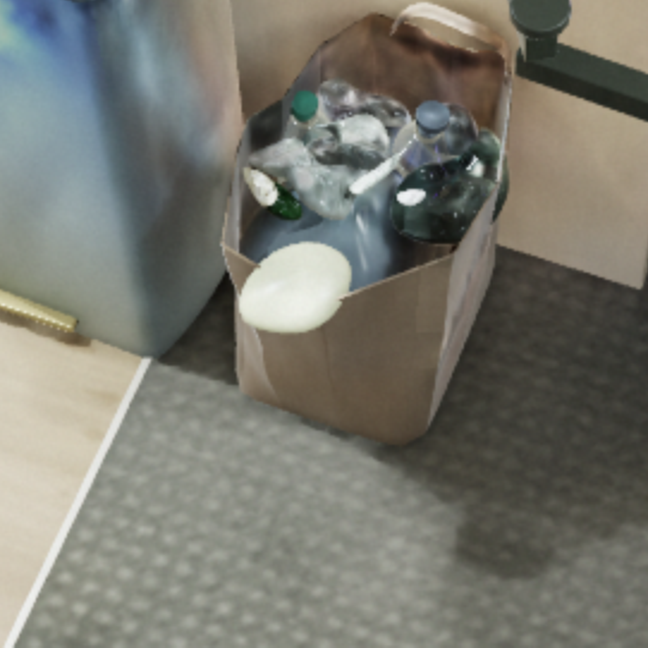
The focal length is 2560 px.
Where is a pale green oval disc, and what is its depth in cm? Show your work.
Position in the image: (297, 302)
Edges: (258, 327), (334, 251)
Size in the image = √((334 − 258)² + (327 − 251)²) = 107 px
True size ≈ 9.9 cm
Depth = focal length × true size ÷ size in the image = 2560 × 9.9 ÷ 107 = 236.9 cm
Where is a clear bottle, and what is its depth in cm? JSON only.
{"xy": [419, 154], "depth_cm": 250.4}
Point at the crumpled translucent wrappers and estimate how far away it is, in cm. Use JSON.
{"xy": [331, 190], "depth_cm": 245.5}
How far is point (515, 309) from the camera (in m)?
2.77
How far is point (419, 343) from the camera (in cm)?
249.4
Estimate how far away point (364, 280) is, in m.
2.52
